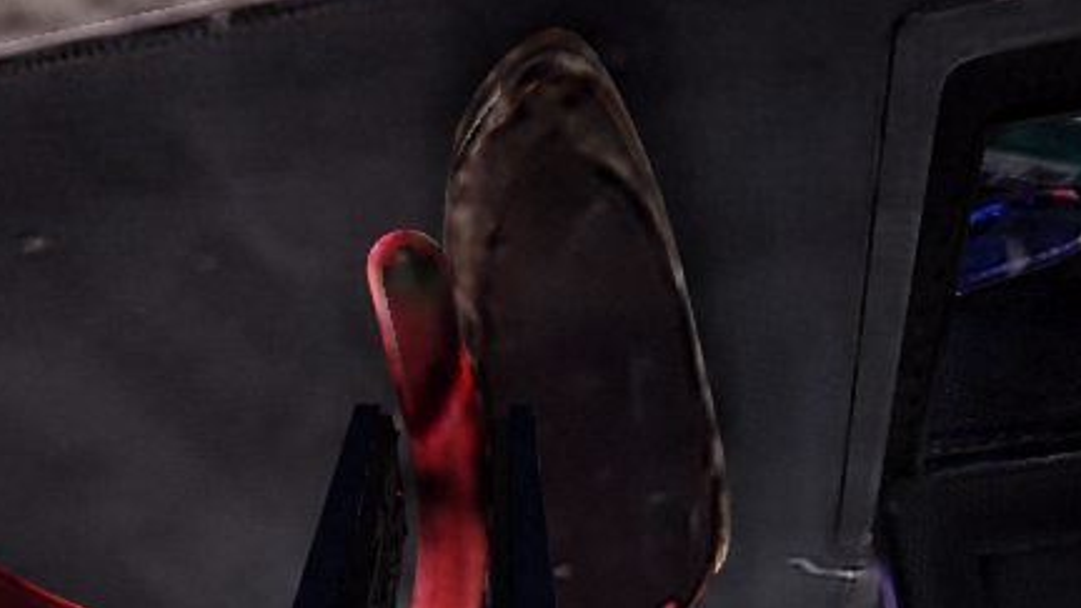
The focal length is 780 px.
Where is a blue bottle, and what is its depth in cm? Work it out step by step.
Pixel: (1017, 231)
Edges: (1004, 200), (1028, 272)
Apparent size = √((1028 - 1004)² + (272 - 200)²) = 76 px
Physical size ≈ 2.5 cm
Depth = focal length · physical size / apparent size = 780 · 2.5 / 76 = 25.7 cm
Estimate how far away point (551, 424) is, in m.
0.167
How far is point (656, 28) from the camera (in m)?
0.147
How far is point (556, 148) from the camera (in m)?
0.135
